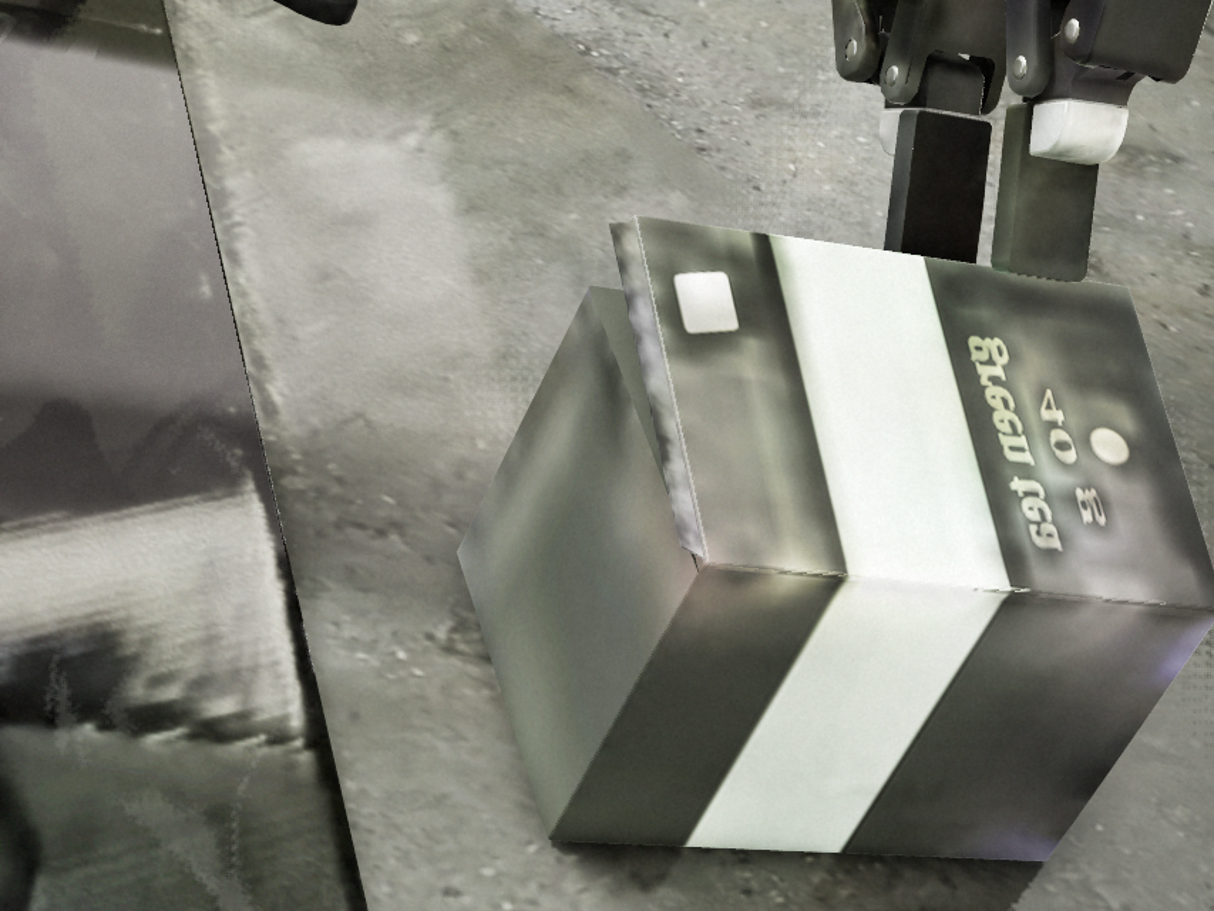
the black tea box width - 16.5 cm
